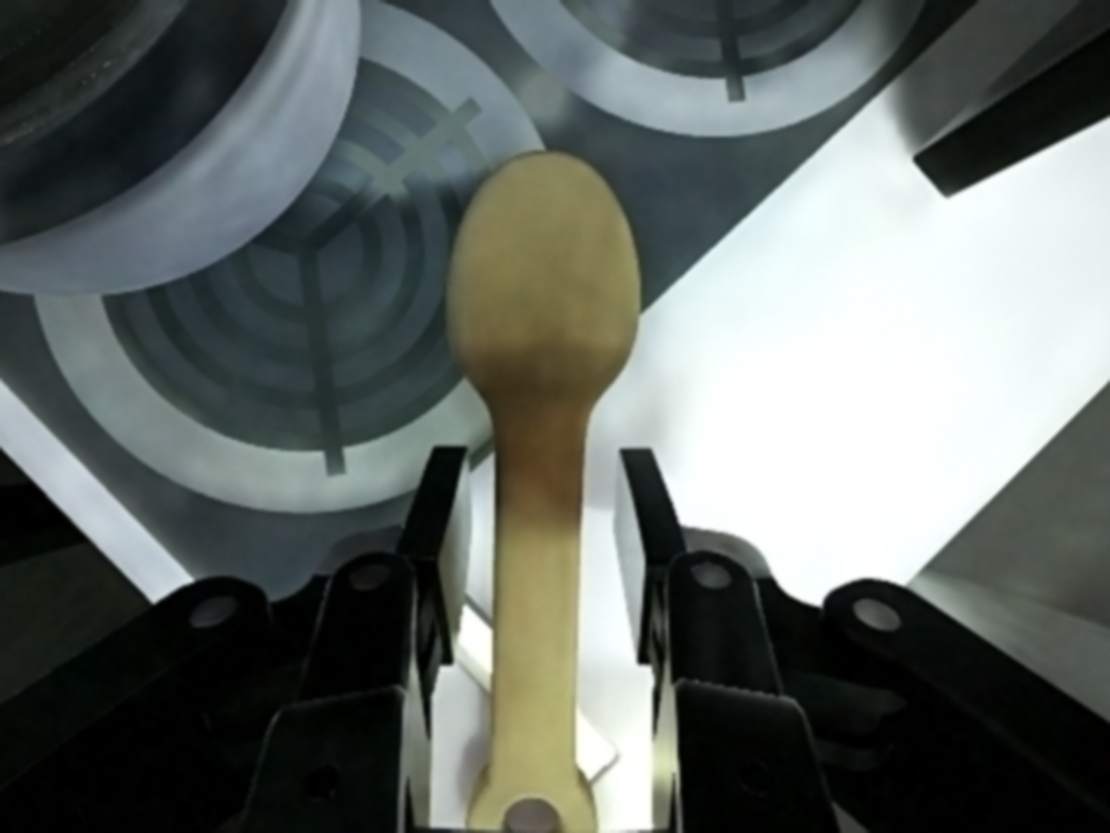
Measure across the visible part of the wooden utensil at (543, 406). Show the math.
Actual span ~ 13.9 cm
Edge pixels: (543, 150), (543, 800)
Apparent span = 800 - 150 = 650 px
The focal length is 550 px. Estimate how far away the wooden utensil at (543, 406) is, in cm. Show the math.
Distance = focal length * actual span / apparent span = 550 * 13.9 / 650 = 11.8 cm
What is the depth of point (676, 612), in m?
0.067
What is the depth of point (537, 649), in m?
0.116
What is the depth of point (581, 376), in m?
0.116
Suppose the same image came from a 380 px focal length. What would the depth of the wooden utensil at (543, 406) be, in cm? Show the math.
Distance = focal length * actual span / apparent span = 380 * 13.9 / 650 = 8.1 cm
